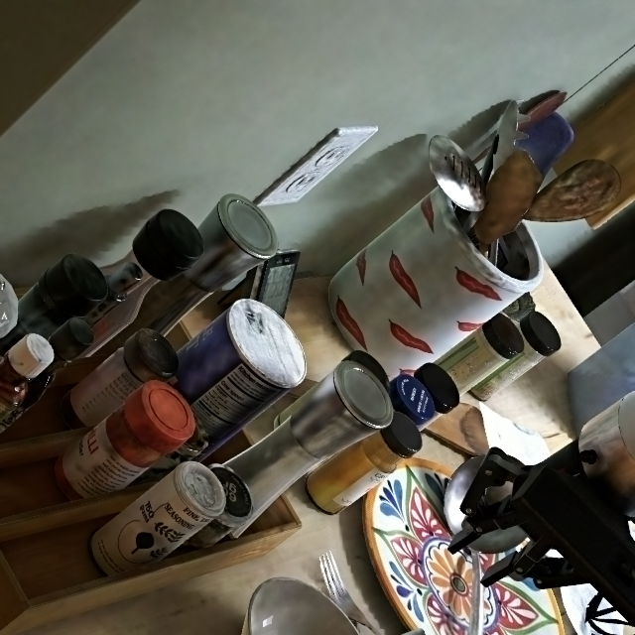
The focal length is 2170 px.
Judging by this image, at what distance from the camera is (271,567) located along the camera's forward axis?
1.878m

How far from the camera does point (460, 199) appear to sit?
200.8 centimetres

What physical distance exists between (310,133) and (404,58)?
0.349 ft

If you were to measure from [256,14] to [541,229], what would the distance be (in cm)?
113.4

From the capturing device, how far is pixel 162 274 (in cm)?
172.4

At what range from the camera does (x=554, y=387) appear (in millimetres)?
2452

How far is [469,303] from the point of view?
2130mm

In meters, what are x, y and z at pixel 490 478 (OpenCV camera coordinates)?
(0.139, 0.130, 1.747)

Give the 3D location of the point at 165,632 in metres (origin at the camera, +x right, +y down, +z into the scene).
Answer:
(-0.121, 0.251, 1.728)

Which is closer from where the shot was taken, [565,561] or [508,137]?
[565,561]

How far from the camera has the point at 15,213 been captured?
1.638m

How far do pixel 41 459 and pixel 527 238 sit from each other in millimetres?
673

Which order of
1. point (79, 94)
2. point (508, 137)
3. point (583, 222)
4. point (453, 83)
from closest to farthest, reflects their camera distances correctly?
point (79, 94) → point (453, 83) → point (508, 137) → point (583, 222)

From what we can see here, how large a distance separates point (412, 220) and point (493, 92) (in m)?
0.186

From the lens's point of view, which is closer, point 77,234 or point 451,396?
point 77,234

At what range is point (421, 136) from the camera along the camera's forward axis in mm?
2018

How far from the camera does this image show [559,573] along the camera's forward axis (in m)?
1.776
